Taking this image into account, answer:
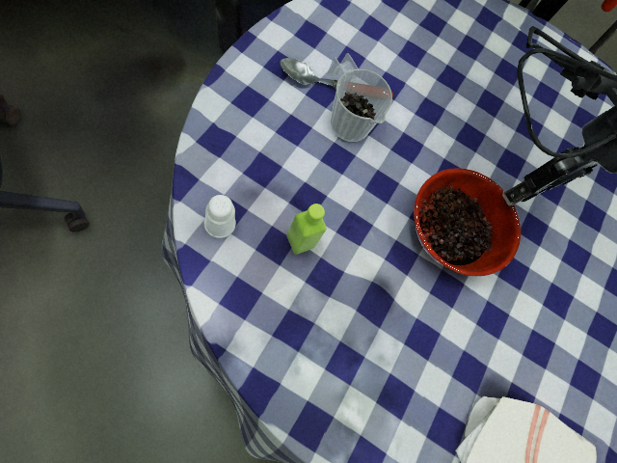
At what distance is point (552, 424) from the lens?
0.641m

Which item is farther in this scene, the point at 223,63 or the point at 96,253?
the point at 96,253

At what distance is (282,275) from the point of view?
65.7 centimetres

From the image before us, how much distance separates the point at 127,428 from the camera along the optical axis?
1206 mm

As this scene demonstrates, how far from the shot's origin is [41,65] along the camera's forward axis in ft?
4.879

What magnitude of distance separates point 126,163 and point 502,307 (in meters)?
1.161

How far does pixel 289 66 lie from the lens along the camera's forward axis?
75.5 cm

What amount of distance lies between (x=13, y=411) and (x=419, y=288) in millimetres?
1077

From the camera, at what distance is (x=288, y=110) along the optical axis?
2.446 feet

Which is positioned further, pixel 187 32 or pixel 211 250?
pixel 187 32

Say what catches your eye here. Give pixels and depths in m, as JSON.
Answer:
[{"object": "green bottle", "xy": [300, 239], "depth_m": 0.614}, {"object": "clear measuring cup", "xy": [345, 123], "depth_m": 0.697}, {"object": "dark brown chunks", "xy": [432, 230], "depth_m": 0.688}, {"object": "white shaker bottle", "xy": [218, 205], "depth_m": 0.596}, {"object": "desk chair", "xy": [12, 199], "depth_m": 1.177}, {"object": "red bowl", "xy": [475, 181], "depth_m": 0.713}]

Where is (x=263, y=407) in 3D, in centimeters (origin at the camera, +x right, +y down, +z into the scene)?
(-5.7, 22.2, 59.6)

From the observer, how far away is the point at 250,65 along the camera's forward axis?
2.492 feet

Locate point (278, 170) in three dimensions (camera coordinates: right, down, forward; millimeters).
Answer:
(-46, -92, 708)

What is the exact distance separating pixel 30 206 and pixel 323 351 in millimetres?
947

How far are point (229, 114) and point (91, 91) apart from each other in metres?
0.990

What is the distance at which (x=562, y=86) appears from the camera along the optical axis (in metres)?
0.873

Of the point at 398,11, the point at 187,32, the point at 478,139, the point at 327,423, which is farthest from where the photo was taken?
the point at 187,32
